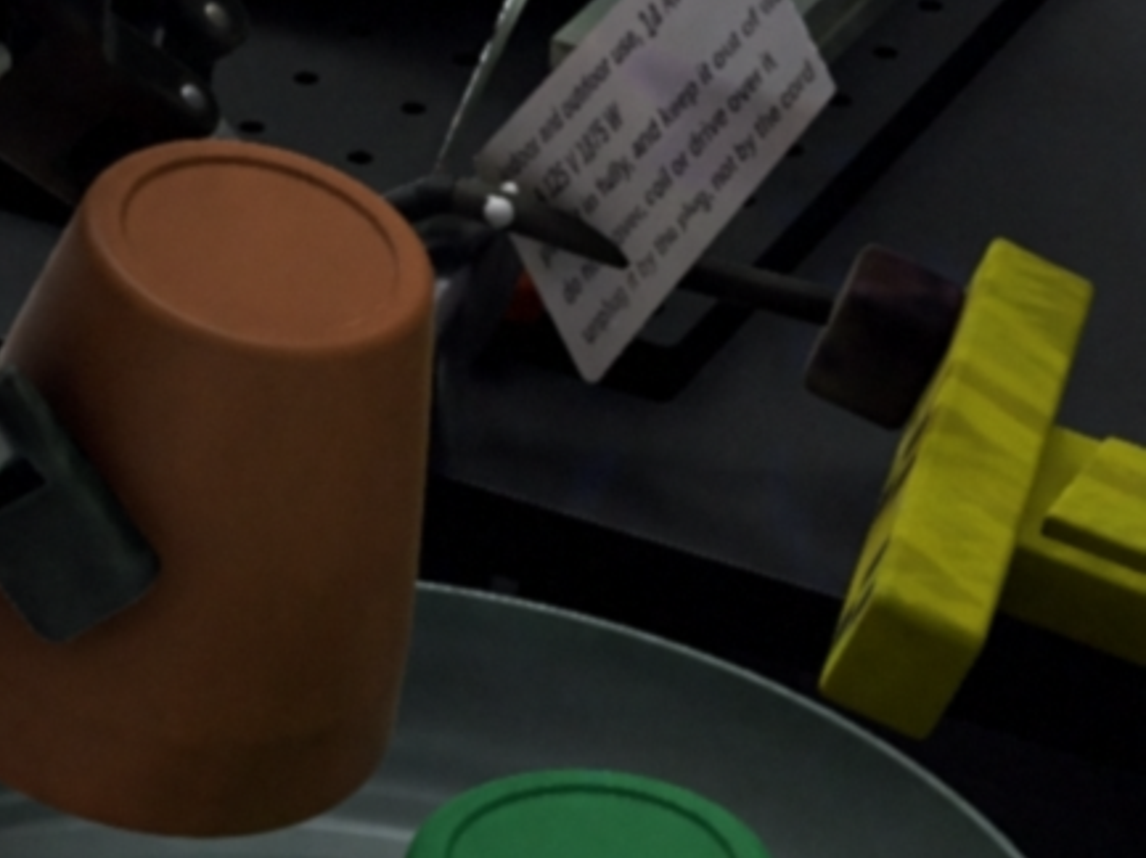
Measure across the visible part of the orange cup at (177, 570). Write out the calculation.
Physical span ≈ 10.0 cm
Opposite edges: (79, 817), (338, 170)
Apparent span = sqrt((338 - 79)^2 + (817 - 170)^2) = 697 px
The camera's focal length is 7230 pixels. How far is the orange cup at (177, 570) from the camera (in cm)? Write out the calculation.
Depth = focal length * physical span / apparent span = 7230 * 10.0 / 697 = 103.7 cm
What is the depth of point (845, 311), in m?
1.375
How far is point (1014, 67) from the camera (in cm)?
155.8
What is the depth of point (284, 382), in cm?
100.3
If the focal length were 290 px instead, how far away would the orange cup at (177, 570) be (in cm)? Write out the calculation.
Depth = focal length * physical span / apparent span = 290 * 10.0 / 697 = 4.2 cm
